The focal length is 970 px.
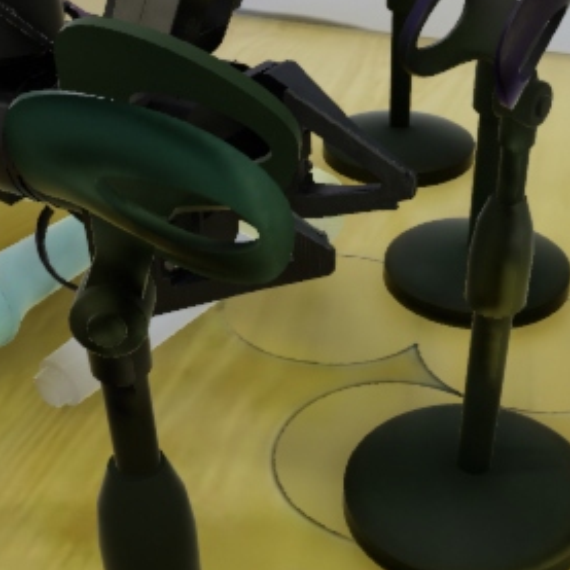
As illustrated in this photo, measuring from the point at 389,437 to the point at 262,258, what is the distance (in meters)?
0.28

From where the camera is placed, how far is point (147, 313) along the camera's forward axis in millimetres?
209

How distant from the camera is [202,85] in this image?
0.674ft

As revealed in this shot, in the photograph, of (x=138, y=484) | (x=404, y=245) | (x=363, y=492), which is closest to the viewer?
(x=138, y=484)

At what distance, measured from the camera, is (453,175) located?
0.71 metres

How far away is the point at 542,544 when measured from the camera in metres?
0.39

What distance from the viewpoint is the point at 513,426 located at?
0.45 meters

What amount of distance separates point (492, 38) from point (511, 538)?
0.20 m

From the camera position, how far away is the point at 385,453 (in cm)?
43.9

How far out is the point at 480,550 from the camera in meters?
0.39

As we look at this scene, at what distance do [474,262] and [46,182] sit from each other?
21.2 centimetres

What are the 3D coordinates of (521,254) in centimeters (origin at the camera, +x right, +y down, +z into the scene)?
(8.7, -1.2, 35.4)

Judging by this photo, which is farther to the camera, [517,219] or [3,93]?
[3,93]

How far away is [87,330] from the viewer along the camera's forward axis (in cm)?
20.7

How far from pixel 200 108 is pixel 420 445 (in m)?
0.17

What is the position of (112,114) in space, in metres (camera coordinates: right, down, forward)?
(-0.028, -0.028, 0.171)

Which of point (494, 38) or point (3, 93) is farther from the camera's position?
point (3, 93)
